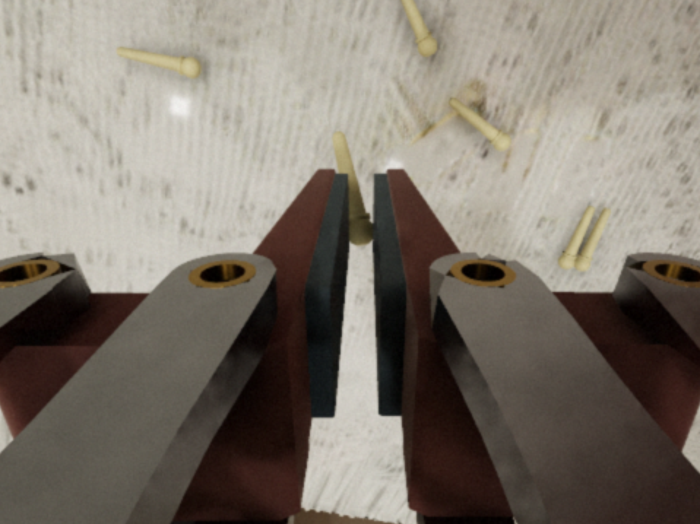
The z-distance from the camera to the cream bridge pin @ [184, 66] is 16.8 cm.
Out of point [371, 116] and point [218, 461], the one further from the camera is point [371, 116].
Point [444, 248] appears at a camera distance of 6.1 cm.
